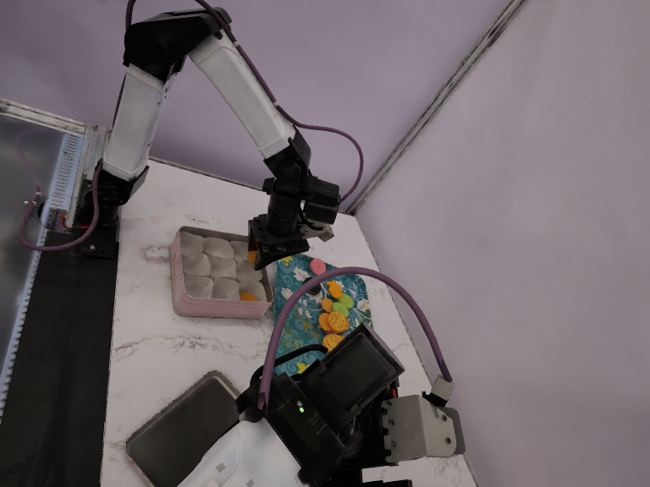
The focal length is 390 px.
Input: Is it the paper cup seen at (217, 248) or the pink box seen at (219, 311) that's closer to the camera? Reply in plain English.
Output: The pink box is closer to the camera.
Input: In this picture, how far from the camera is pixel (453, 436) in metres? A rough figure will do. Reply in plain English.
Output: I'd say 0.37 m.
Input: How far into the scene is pixel (297, 402), counting from the camera in metres? A rough figure will do. Reply in plain English.
Output: I'd estimate 0.29 m.
Input: What's the camera depth reading for pixel (141, 151) in metres? A rough figure will do. Reply in plain English.
Output: 0.64 m.
Input: For the log: distance between the pink box seen at (219, 311) and the paper cup seen at (217, 248) in metres? A rough figure will do. Reply in plain English.
Output: Just about 0.18 m.
Input: What's the camera depth reading for pixel (377, 476) in metres? A rough figure will do. Reply in plain English.
Output: Looks like 0.71 m.
Input: Range to pixel (380, 390) in metres? A rough figure will do. Reply in plain English.
Output: 0.35 m from the camera.
Input: Pixel (457, 484) — depth in metres? A rough figure will do. Reply in plain English.
Output: It's 0.80 m away.
